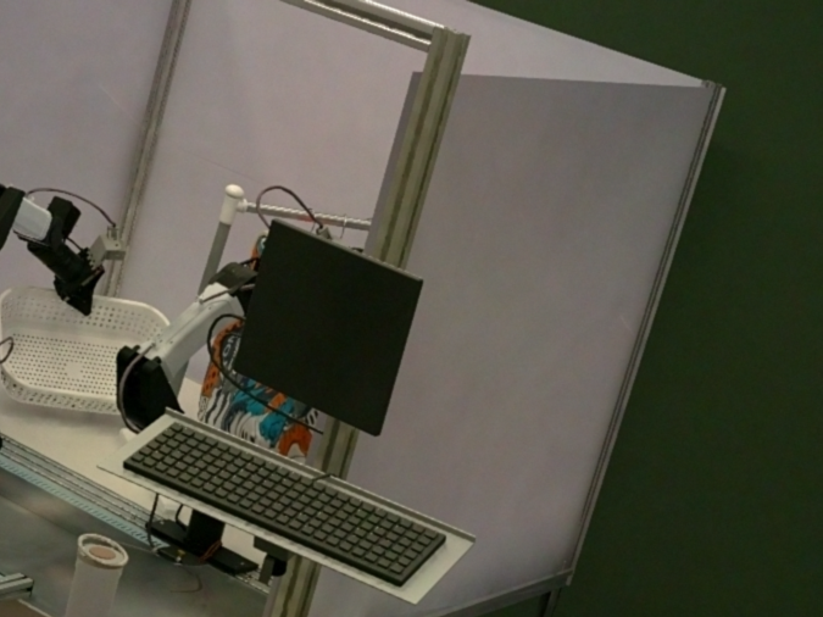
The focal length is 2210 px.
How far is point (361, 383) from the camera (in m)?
3.084
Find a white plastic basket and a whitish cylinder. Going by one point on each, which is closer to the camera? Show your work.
White plastic basket: pixel (11, 384), depth ≈ 416.4 cm
Whitish cylinder: pixel (104, 562), depth ≈ 313.5 cm
Comparison: 313.5 < 416.4
Closer to the camera: whitish cylinder
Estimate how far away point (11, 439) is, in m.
4.036
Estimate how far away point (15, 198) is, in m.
3.910
